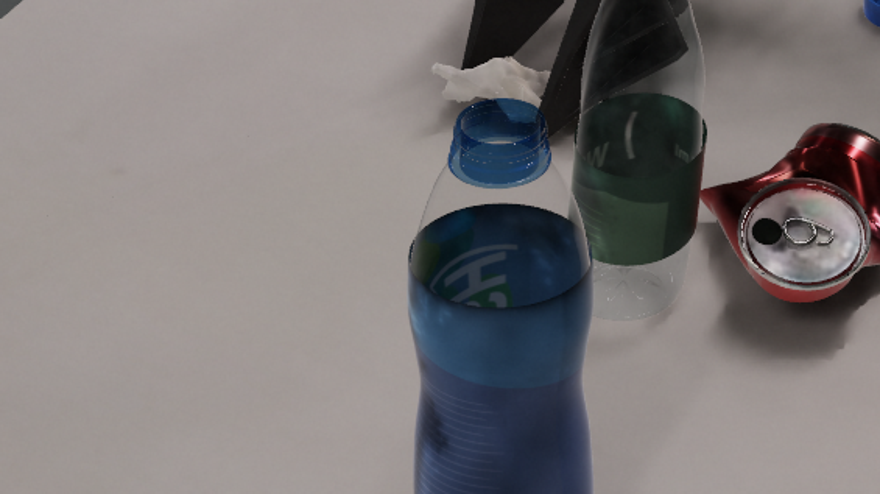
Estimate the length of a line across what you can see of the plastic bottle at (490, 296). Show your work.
Physical size ≈ 7.2 cm
Edges: (406, 296), (593, 296)
Size in pixels = 593 − 406 = 187 px
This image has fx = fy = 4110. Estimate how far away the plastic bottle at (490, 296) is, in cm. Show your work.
Depth = focal length × physical size ÷ size in pixels = 4110 × 7.2 ÷ 187 = 158.2 cm
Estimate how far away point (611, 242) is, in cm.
178.7
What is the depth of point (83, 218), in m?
1.880
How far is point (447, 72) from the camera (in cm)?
192.4
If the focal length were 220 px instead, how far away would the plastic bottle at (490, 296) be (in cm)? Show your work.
Depth = focal length × physical size ÷ size in pixels = 220 × 7.2 ÷ 187 = 8.5 cm
